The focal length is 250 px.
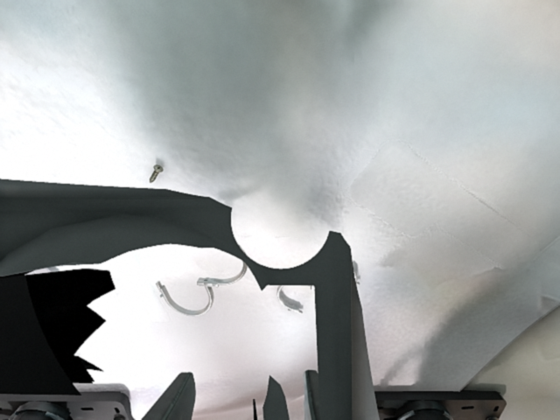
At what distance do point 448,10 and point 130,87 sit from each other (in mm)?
197

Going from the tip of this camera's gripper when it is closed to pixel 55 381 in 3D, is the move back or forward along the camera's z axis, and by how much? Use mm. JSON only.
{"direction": "back", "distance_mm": 89}

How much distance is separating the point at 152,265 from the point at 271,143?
0.548ft

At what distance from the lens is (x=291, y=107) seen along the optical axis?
0.171m

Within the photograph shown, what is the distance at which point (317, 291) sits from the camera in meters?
0.017

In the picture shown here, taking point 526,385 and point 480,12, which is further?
point 526,385

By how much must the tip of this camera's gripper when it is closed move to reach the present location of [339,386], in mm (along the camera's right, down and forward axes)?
(17, -57, -84)

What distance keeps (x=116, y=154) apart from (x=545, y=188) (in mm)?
331

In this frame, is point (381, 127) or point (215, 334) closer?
point (381, 127)

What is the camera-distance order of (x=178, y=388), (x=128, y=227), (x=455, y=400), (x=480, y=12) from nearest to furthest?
(x=128, y=227) < (x=178, y=388) < (x=480, y=12) < (x=455, y=400)

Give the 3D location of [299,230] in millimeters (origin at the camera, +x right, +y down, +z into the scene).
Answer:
(18, 18, 224)

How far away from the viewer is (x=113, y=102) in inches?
6.81

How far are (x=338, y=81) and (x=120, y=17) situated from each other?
0.138 metres

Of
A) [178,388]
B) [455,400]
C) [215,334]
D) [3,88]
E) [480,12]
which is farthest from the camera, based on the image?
[455,400]

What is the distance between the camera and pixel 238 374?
0.297m

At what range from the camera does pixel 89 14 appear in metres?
0.149

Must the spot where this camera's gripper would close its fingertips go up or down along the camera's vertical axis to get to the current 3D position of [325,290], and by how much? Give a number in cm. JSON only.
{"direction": "up", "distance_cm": 6.3}

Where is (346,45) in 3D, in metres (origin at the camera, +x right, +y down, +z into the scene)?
(0.040, -0.100, 0.153)

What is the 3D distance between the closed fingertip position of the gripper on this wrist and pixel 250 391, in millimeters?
257

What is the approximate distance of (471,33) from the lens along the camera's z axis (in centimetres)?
14.3

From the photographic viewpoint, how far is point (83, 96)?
0.172m

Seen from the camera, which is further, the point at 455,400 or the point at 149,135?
the point at 455,400

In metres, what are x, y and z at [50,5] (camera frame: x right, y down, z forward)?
(-0.136, -0.121, 0.147)

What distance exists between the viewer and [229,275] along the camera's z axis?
0.815ft

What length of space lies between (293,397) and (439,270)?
230mm

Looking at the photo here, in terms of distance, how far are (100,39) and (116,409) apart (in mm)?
389

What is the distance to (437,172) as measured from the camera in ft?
0.630
